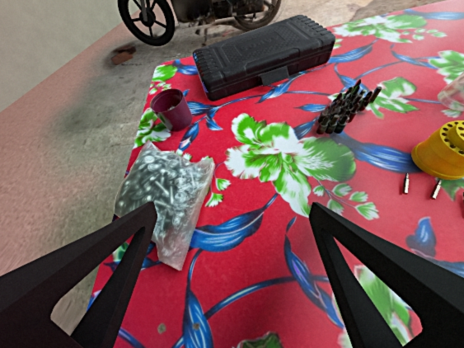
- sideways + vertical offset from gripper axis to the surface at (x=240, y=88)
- 0.5 inches right, 1.9 inches up
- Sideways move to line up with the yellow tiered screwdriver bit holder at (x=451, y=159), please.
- 8.5 inches right
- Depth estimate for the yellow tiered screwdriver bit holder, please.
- Approximately 6.5 inches
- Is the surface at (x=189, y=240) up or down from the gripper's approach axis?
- Down
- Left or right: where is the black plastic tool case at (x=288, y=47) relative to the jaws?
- Right
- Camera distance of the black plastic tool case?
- Approximately 11.4 inches
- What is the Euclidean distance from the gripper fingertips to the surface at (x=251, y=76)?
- Approximately 10.2 inches
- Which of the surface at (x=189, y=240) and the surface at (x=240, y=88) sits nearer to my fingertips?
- The surface at (x=189, y=240)
